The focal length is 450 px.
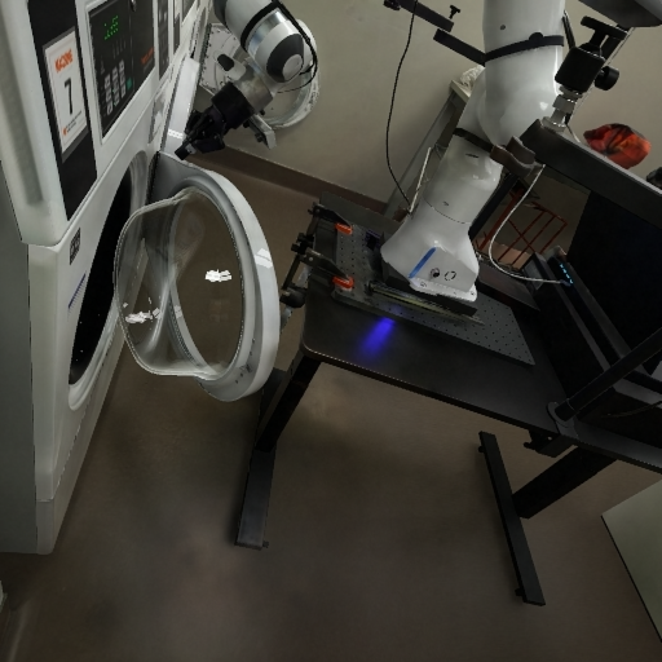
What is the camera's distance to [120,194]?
0.955 m

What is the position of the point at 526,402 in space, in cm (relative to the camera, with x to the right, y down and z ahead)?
(37.0, 13.6, 84.4)

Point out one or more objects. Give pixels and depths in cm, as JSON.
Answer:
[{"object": "dark flat rectangular slab", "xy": [502, 283], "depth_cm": 110.0}]

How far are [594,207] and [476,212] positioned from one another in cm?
39.5

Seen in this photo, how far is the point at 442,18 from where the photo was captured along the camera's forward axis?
118.5 cm

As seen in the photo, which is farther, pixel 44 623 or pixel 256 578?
pixel 256 578

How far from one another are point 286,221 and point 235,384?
174.7 centimetres

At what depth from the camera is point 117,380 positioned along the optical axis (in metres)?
1.380

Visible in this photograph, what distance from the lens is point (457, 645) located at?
1.231 meters

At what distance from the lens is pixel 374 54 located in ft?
7.619

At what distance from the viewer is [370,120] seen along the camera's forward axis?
100.49 inches

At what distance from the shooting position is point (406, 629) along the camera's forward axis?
1.208m

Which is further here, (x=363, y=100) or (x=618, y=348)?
(x=363, y=100)

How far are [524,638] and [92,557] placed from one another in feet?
4.025

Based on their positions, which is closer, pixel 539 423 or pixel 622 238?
pixel 539 423

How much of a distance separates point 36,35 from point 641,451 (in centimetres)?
111.2

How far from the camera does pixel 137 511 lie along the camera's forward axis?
114.3cm

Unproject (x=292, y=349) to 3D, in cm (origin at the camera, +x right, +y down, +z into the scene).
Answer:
(-15.3, 7.5, 179.4)
